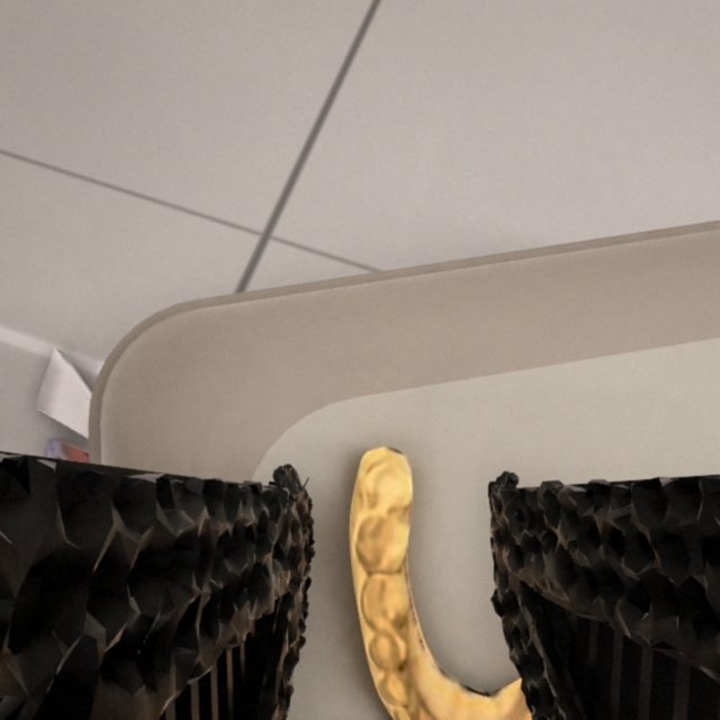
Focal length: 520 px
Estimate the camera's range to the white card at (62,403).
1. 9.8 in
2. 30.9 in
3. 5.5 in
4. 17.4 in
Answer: 1
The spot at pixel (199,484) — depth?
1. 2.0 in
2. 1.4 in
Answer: 2
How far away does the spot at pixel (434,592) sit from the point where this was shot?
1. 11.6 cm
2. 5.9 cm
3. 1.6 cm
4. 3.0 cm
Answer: 1
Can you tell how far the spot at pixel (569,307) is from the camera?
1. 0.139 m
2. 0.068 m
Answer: 1
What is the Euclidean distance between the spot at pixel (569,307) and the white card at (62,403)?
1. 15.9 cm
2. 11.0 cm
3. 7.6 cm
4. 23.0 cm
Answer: 4
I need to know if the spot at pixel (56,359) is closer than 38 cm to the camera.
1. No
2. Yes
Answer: 2
